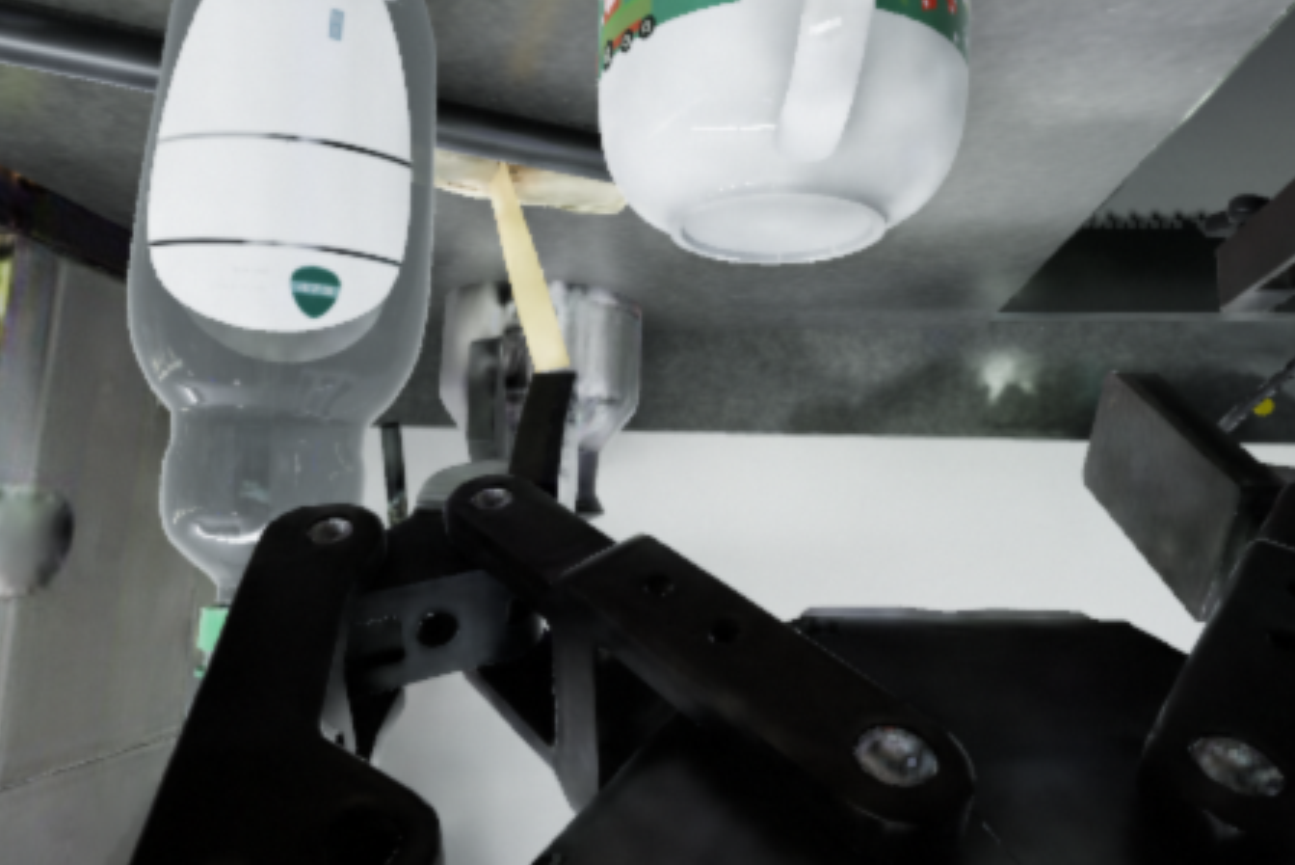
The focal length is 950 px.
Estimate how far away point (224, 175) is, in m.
0.28
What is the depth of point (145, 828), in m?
0.07
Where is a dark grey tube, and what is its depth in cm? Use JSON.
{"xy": [59, 44], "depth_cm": 35.9}
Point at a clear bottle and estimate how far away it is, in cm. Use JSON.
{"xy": [342, 224], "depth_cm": 28.7}
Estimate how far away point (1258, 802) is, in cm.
6.9
